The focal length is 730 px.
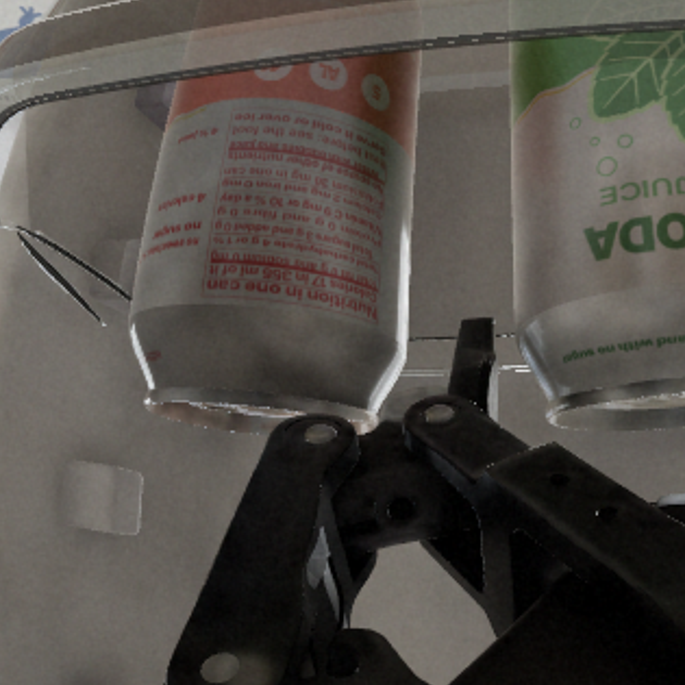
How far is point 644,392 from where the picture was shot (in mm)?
117

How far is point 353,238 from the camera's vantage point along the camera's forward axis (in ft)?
0.494

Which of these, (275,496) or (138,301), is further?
(138,301)

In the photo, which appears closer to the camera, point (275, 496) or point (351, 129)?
point (275, 496)

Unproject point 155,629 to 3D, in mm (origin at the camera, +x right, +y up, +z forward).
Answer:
(-59, -87, 207)

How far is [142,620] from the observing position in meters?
0.203

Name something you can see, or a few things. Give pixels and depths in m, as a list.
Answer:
- green soda can (612, 166): 0.123 m

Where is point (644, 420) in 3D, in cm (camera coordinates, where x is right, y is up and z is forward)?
(7.1, -2.1, 16.3)

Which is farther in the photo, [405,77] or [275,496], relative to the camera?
[405,77]

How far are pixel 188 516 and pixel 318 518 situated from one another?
0.465 ft

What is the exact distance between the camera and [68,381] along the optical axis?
0.621 feet

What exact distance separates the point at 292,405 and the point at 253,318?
0.018 m

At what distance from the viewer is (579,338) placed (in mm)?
125

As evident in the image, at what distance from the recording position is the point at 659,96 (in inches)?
4.78

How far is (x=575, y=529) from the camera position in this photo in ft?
0.257

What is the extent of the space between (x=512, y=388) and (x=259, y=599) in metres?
0.144

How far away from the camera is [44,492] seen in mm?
178

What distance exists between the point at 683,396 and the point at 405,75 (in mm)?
102
